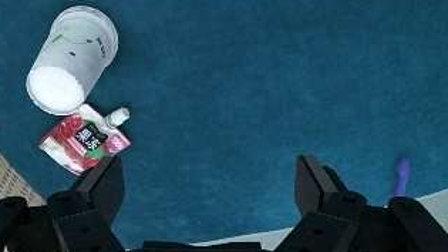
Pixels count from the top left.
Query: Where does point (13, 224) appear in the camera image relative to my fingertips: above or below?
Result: below
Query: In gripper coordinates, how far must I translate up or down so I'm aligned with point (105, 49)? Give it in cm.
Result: 4.1 cm up
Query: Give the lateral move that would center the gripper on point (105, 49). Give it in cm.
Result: 10.3 cm to the left
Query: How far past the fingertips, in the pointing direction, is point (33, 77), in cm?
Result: about 13.1 cm
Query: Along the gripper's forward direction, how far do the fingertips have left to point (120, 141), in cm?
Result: about 26.6 cm
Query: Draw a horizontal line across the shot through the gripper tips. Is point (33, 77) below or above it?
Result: above
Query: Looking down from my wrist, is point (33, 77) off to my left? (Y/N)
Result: Y
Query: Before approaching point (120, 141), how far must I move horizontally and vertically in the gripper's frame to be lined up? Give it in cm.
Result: 11.9 cm to the left, 8.1 cm down
